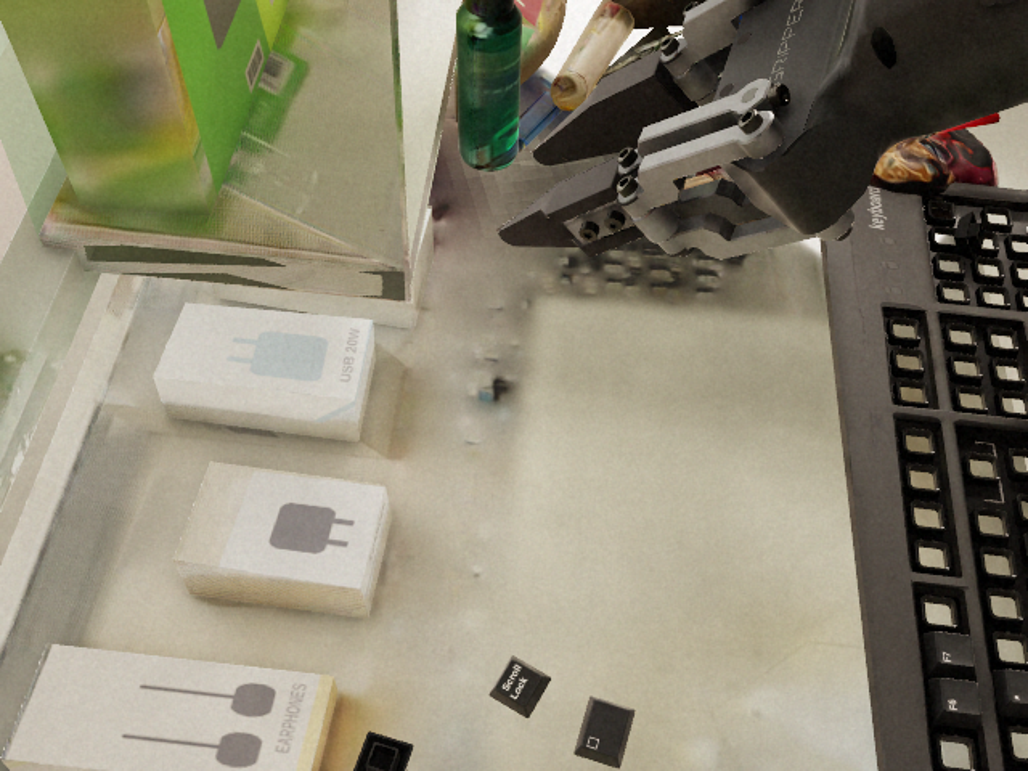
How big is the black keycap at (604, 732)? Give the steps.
Real size ~ 2.2 cm
Edge pixels: (596, 761), (613, 702)
Size in the image = sqrt((613 - 596)**2 + (761 - 702)**2) = 61 px
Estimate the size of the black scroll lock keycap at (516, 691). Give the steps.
Real size ~ 1.7 cm
Edge pixels: (508, 706), (532, 666)
Size in the image = sqrt((532 - 508)**2 + (706 - 666)**2) = 47 px
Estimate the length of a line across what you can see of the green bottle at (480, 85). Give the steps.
Real size ~ 3.1 cm
Edge pixels: (458, 85), (520, 85)
Size in the image = 520 - 458 = 62 px
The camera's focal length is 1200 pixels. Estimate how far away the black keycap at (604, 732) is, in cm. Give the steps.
Distance = focal length * real size / size in the image = 1200 * 2.2 / 61 = 43.3 cm
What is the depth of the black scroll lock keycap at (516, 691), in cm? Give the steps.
Distance = focal length * real size / size in the image = 1200 * 1.7 / 47 = 43.4 cm
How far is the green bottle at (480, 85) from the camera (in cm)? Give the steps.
Distance = focal length * real size / size in the image = 1200 * 3.1 / 62 = 60.0 cm
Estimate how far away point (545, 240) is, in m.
0.365
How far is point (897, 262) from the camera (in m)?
0.586
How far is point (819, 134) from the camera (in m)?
0.273
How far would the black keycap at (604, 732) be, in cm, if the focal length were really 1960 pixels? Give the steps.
Distance = focal length * real size / size in the image = 1960 * 2.2 / 61 = 70.7 cm
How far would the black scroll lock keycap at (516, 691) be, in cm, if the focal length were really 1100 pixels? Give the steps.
Distance = focal length * real size / size in the image = 1100 * 1.7 / 47 = 39.8 cm
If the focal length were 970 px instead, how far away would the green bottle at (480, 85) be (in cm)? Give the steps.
Distance = focal length * real size / size in the image = 970 * 3.1 / 62 = 48.5 cm
